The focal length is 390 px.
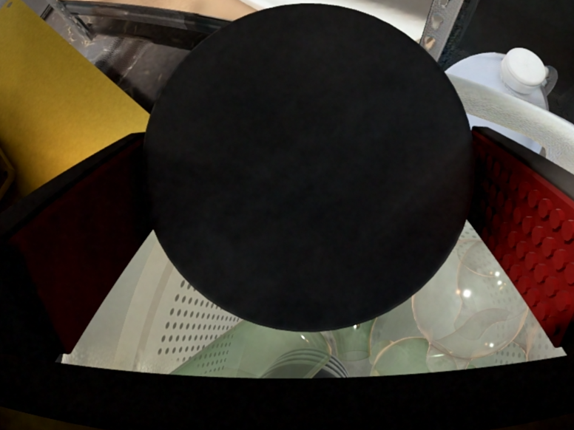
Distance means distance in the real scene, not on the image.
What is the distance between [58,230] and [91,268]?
0.040 feet

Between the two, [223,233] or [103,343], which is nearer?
[223,233]

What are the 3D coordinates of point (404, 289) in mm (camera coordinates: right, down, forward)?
(26, 17, 83)

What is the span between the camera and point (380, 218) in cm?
8.4

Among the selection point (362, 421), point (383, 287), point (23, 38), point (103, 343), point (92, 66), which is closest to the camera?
point (362, 421)

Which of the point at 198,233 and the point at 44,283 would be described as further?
the point at 198,233

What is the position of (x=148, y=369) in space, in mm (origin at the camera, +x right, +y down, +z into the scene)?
(-87, 93, 219)

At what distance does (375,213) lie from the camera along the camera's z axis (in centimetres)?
8.4

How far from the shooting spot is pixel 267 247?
0.279 ft

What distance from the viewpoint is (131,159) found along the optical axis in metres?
0.082

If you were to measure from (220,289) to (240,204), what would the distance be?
0.019m

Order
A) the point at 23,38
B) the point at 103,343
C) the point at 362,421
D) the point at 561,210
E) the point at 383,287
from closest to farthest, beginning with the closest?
the point at 362,421 → the point at 561,210 → the point at 383,287 → the point at 103,343 → the point at 23,38

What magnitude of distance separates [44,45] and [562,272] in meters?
0.608

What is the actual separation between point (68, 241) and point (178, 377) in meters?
0.045

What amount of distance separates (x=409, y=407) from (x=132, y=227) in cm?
7.5

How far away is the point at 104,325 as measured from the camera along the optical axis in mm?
175

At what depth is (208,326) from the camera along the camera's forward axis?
11.37 inches

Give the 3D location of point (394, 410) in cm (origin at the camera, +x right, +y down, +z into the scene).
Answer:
(0.6, 1.2, 2.1)

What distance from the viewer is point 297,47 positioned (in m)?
0.085

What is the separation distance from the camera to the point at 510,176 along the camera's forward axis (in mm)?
66

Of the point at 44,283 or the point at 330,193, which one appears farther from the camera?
the point at 330,193

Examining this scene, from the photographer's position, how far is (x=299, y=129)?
0.085 m

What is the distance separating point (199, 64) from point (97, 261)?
0.162 ft
